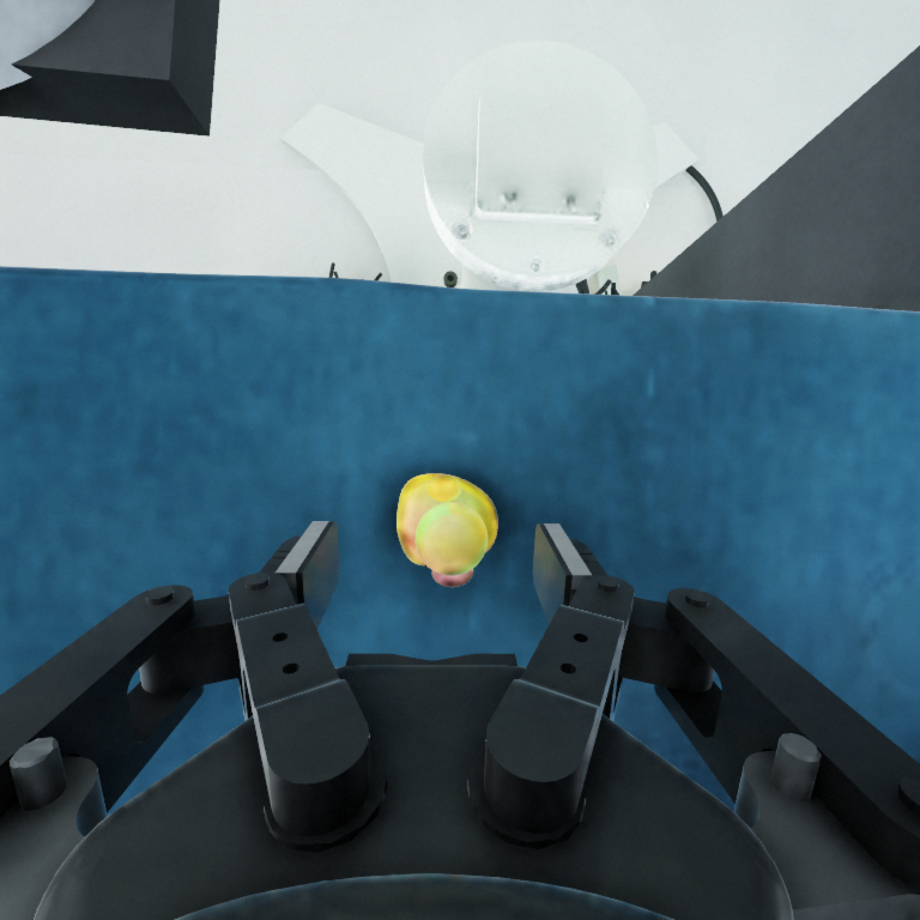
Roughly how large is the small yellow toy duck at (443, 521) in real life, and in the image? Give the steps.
Physical size ≈ 3.4 cm
Edges: (417, 564), (469, 482)
Apparent size = √((469 − 417)² + (564 − 482)²) = 97 px
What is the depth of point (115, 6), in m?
0.157
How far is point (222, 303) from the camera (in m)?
0.183
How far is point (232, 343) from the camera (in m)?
0.183
